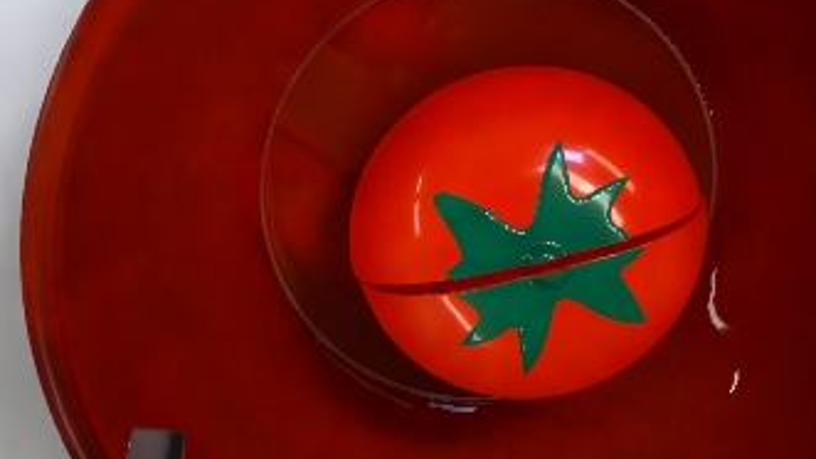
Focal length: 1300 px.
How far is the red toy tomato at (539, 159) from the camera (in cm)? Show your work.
Actual size: about 5.3 cm
Opposite edges: (352, 207), (667, 128)
Size in the image = sqrt((667 - 352)^2 + (207 - 128)^2) = 325 px
Distance from the camera = focal length * actual size / size in the image = 1300 * 5.3 / 325 = 21.2 cm
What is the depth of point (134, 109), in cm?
22.2
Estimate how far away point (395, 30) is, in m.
0.246
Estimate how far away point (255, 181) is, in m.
0.256
